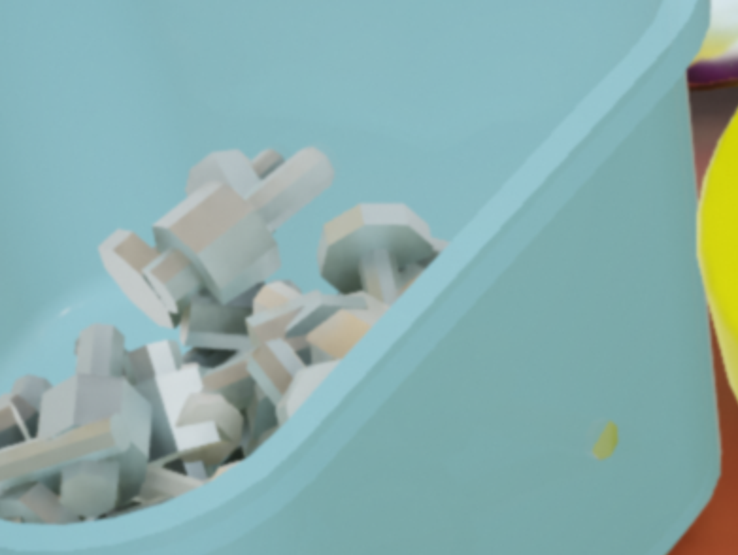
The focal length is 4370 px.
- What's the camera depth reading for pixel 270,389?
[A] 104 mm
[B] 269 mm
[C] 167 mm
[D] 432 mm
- D
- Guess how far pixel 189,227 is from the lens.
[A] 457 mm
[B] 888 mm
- A
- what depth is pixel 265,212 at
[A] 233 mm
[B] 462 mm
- B
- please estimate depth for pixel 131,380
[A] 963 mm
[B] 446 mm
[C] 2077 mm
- B
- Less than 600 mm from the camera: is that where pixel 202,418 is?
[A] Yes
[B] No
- A
